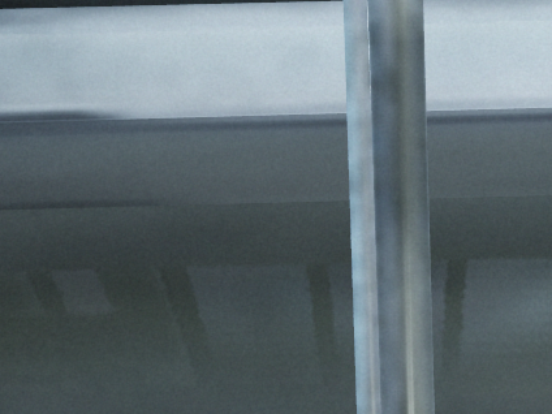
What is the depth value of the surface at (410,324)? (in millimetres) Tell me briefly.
The distance from the camera to the surface at (410,324) is 78mm.
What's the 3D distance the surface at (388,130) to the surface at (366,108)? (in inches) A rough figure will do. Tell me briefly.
The vector from the surface at (388,130) to the surface at (366,108) has a length of 4in.
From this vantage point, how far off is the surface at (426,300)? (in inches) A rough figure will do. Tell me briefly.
The surface at (426,300) sits 3in from the camera.
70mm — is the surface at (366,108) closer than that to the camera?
No
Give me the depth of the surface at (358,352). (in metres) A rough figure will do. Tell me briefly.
The z-distance from the camera to the surface at (358,352) is 0.16m.
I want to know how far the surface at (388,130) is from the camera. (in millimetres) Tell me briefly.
In camera coordinates, the surface at (388,130) has a depth of 77mm.
